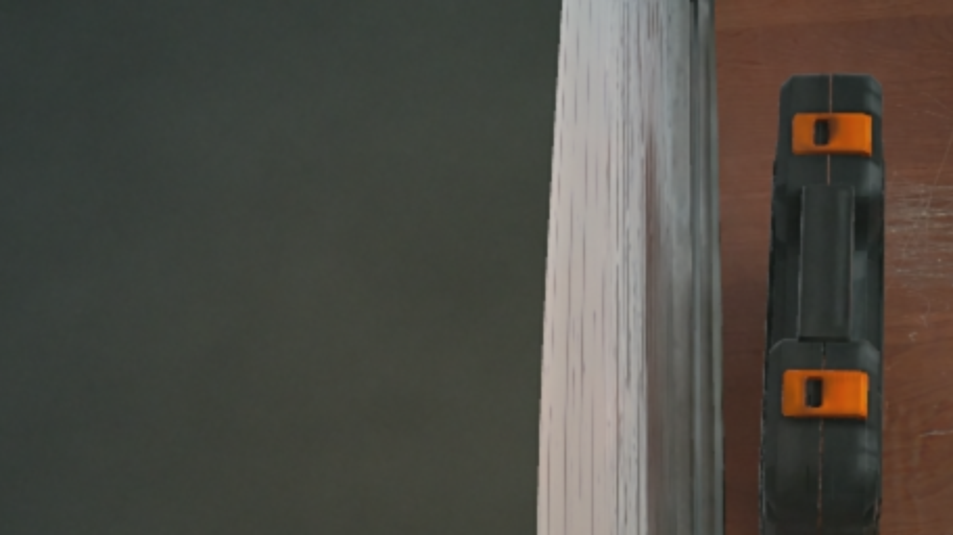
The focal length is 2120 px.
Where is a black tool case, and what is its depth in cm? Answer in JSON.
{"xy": [814, 270], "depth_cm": 148.6}
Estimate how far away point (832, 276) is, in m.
1.481
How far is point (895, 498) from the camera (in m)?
1.704
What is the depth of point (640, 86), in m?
1.604
